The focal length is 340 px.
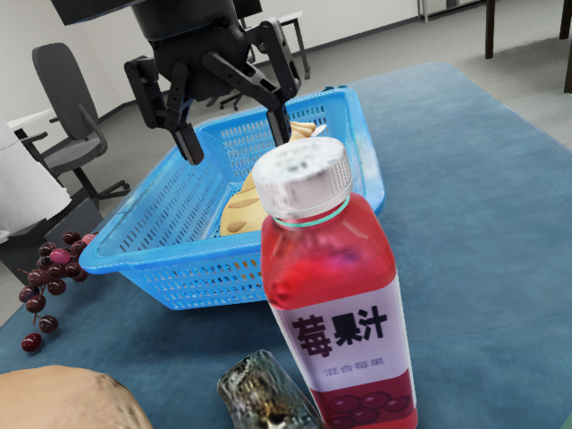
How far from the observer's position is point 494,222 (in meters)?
0.339

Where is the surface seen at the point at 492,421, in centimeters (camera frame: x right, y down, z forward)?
(12.3, 12.3, 20.4)

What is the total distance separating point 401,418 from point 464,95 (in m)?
0.612

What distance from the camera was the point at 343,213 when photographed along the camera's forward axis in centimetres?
14.0

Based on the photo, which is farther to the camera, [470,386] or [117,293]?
[117,293]

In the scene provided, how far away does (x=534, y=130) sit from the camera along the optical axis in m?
0.461

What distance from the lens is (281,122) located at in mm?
300

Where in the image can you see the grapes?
[53,257]

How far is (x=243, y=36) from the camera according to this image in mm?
265

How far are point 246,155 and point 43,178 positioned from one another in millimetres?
419

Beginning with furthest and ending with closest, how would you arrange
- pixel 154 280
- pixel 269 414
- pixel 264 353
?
pixel 154 280 → pixel 264 353 → pixel 269 414

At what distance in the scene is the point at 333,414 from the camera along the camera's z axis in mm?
188

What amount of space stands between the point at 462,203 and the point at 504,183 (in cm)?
5.7

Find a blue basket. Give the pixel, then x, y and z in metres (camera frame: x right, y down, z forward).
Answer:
(186,258), at (-0.073, 0.033, 0.252)

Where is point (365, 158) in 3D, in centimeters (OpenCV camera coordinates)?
(6.9, -4.9, 29.7)

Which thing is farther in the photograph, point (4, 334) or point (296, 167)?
point (4, 334)

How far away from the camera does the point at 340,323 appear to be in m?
0.148

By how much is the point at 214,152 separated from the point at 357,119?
263 mm

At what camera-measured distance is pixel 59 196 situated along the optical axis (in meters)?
0.681
